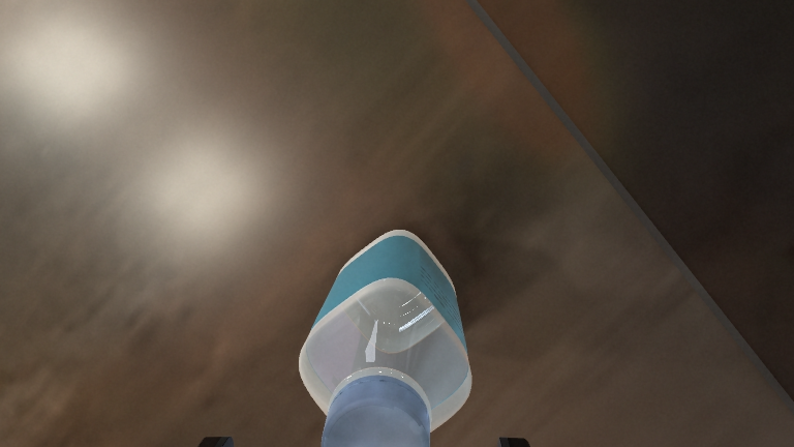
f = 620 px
Q: The spot at [406, 254] sideways from the fingers: how far?
A: 0.7 cm to the right
Q: Is the fingertip distance to the spot at [400, 397] shorter than 1 cm?
(1) No
(2) Yes
A: 1
Q: how far is the spot at [420, 413] off the gripper centerline, left or right?
A: 1.4 cm to the right
Q: what's the forward distance to the spot at [420, 413] from the fingertips along the tool axis
A: 1.7 cm
